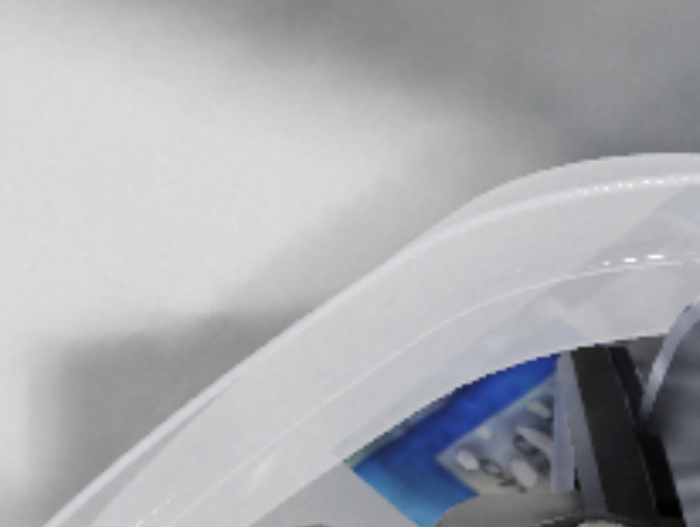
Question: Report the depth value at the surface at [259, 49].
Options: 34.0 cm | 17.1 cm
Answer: 17.1 cm

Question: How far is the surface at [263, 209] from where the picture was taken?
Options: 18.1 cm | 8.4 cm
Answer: 18.1 cm

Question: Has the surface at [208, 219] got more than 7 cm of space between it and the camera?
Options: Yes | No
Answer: Yes

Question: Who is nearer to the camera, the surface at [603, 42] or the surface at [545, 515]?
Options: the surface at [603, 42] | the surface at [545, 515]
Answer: the surface at [545, 515]

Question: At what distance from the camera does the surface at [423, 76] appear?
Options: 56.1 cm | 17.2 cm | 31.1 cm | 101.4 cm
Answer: 17.2 cm

